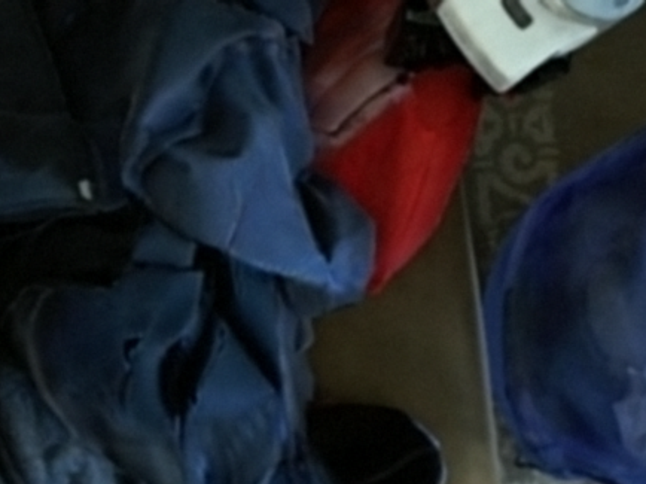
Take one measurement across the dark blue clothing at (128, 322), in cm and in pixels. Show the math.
Real size: about 13.9 cm
Endpoints: (71, 438), (174, 229)
Size in the image = sqrt((174 - 71)^2 + (438 - 229)^2) = 233 px
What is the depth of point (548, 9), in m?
0.444
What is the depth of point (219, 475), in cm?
48.5
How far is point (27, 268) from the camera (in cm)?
43.9
